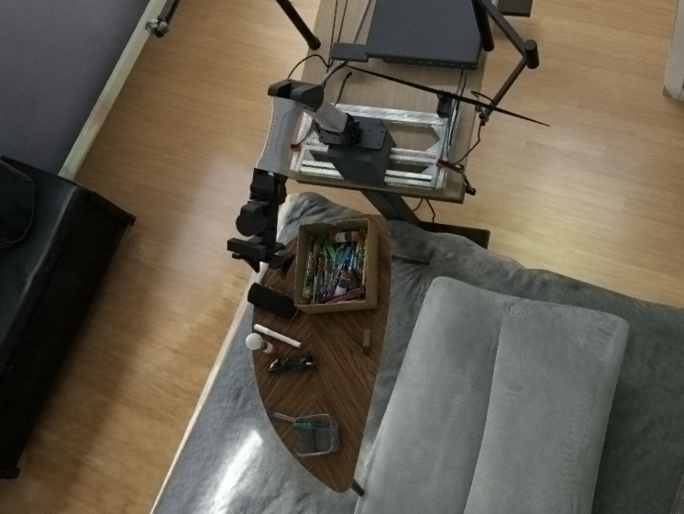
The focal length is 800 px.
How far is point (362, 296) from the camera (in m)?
2.205
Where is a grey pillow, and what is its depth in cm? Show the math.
Position in the image: (536, 433)
Edge pixels: (484, 430), (602, 454)
Apparent span = √((602 - 484)² + (454 - 430)²) = 120 px
True span ≈ 33.4 cm
Depth = focal length · true span / apparent span = 800 · 33.4 / 120 = 222.7 cm
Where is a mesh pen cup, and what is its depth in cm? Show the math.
Position in the image: (329, 437)
Edge pixels: (294, 437), (339, 432)
Apparent span = √((339 - 294)² + (437 - 432)²) = 45 px
True span ≈ 11.8 cm
Depth = focal length · true span / apparent span = 800 · 11.8 / 45 = 209.8 cm
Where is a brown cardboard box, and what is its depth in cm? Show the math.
Position in the image: (300, 278)
Edge pixels: (336, 221), (336, 311)
Apparent span = 311 - 221 = 90 px
True span ≈ 24.3 cm
Depth = focal length · true span / apparent span = 800 · 24.3 / 90 = 216.0 cm
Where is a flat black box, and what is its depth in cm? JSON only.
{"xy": [402, 23], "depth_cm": 256.8}
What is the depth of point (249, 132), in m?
3.552
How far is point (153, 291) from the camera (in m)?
3.422
